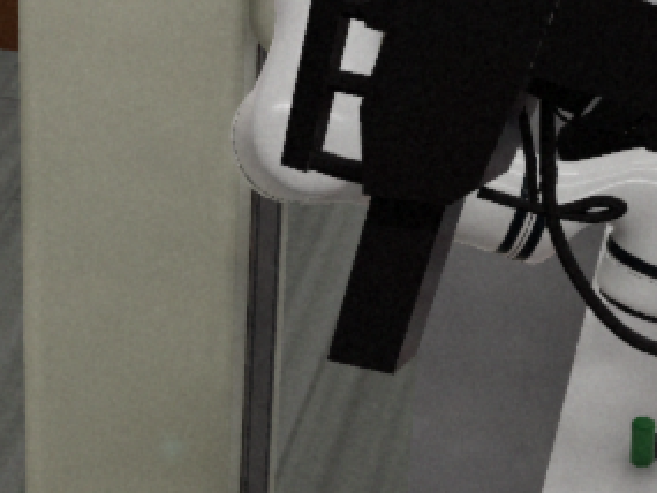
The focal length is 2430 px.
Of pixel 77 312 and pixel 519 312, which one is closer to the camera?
pixel 77 312

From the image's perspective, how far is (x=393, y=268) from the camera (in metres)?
0.815

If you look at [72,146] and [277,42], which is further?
[72,146]

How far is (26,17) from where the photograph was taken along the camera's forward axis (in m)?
1.615

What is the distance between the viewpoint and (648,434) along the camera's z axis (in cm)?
161.3

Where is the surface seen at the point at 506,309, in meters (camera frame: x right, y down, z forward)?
(0.187, 0.067, 2.553)

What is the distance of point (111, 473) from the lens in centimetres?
178.7

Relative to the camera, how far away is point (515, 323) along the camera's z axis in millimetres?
2558

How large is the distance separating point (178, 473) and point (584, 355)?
1.010 feet

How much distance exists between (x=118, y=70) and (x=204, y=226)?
126 millimetres

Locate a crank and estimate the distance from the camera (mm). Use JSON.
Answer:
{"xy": [642, 454], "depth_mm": 1623}

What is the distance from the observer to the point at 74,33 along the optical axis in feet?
5.290

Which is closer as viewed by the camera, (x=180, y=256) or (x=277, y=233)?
(x=180, y=256)

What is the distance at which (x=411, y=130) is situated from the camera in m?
0.780

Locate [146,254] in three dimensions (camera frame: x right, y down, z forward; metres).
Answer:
(-0.126, 0.006, 1.687)

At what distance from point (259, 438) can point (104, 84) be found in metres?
0.370

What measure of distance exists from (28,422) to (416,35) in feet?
3.500

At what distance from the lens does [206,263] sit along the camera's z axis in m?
1.681
